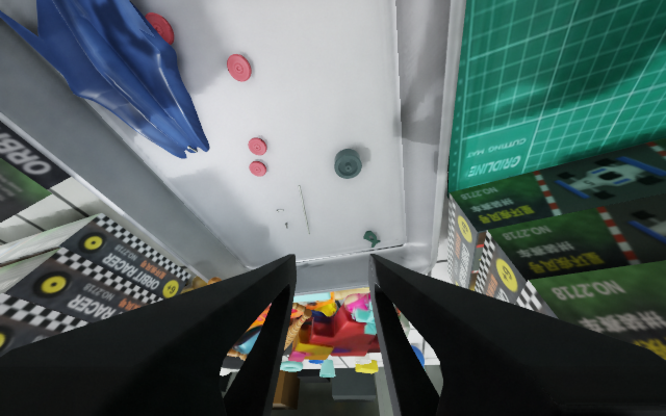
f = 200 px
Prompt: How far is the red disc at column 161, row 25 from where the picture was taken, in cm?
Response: 10.9

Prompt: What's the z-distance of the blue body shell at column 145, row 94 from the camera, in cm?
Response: 12.5

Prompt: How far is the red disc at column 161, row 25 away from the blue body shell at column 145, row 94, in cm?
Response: 4.0

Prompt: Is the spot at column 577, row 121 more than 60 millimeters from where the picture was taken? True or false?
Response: True

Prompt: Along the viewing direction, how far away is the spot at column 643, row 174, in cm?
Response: 13.6

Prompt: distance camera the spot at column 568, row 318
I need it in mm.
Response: 94

